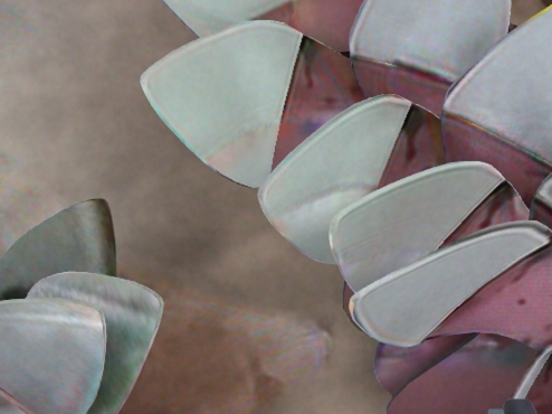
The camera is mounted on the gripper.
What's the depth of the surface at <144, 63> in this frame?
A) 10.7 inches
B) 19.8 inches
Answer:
B
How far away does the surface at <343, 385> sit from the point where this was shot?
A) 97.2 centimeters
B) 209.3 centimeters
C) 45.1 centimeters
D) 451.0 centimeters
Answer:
C
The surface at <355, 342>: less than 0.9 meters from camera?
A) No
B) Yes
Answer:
B
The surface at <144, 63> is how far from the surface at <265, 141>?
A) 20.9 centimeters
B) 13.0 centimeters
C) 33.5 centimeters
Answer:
B
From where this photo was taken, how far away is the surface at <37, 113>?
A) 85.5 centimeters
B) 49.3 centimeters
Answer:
B
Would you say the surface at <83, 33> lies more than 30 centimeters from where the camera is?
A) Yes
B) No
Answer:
A
